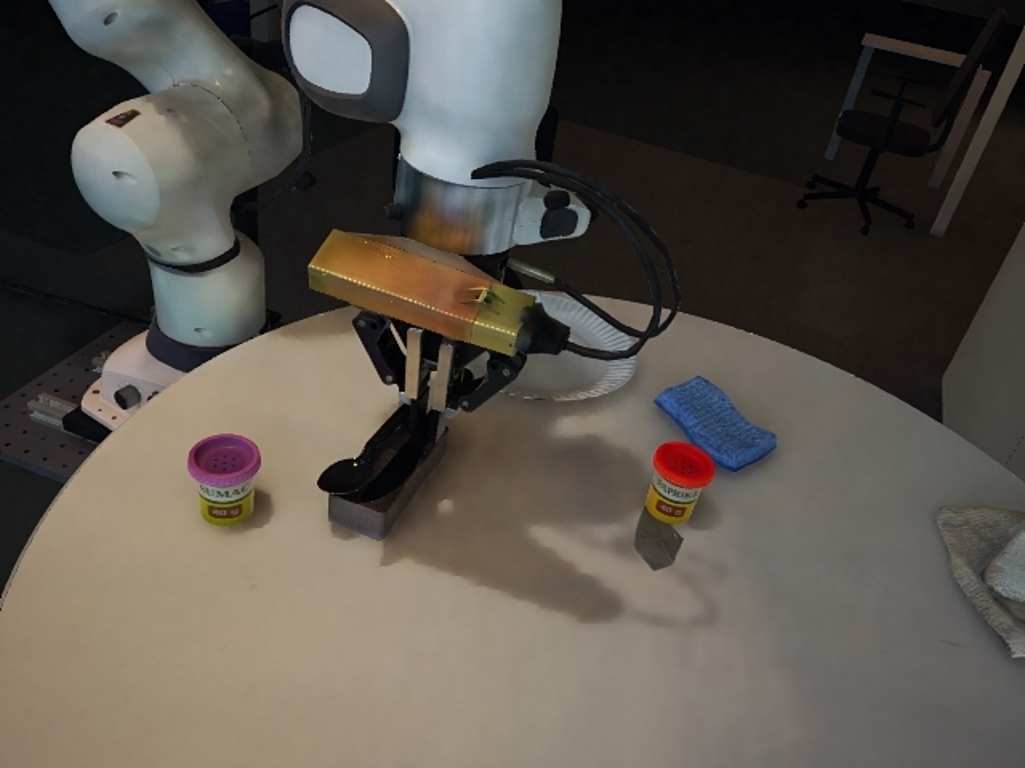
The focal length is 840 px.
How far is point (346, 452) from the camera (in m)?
0.732
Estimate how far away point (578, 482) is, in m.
0.746
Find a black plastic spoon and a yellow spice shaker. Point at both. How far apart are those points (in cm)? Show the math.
Black plastic spoon: pixel (349, 471), depth ≈ 66.5 cm
Yellow spice shaker: pixel (675, 509), depth ≈ 70.8 cm
Offset across the image ≈ 26.7 cm
Depth offset = 70.8 - 66.5 = 4.3 cm
Distance = √(offset across the image² + depth offset²) = √(26.7² + 4.3²) = 27.0 cm
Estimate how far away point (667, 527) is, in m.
0.715
